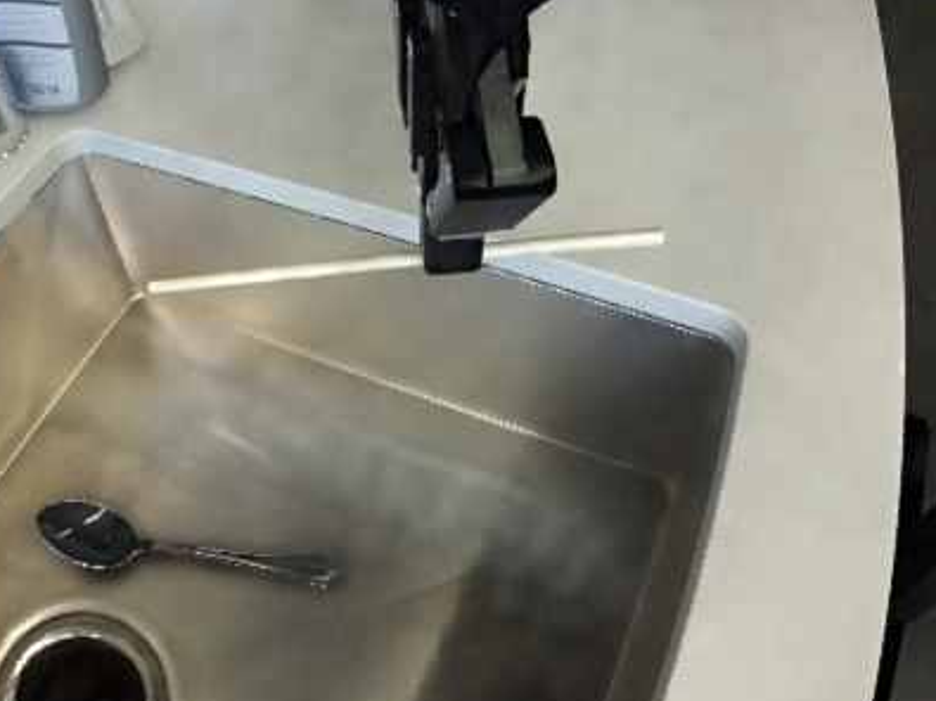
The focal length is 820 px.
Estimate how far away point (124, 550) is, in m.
0.48
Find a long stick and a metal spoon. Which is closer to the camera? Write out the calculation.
Long stick: at (268, 273), depth ≈ 30.4 cm
Metal spoon: at (79, 534), depth ≈ 48.1 cm
Depths: 30.4 < 48.1
Closer to the camera: long stick
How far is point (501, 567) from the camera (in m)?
0.46
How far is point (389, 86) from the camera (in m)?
0.49
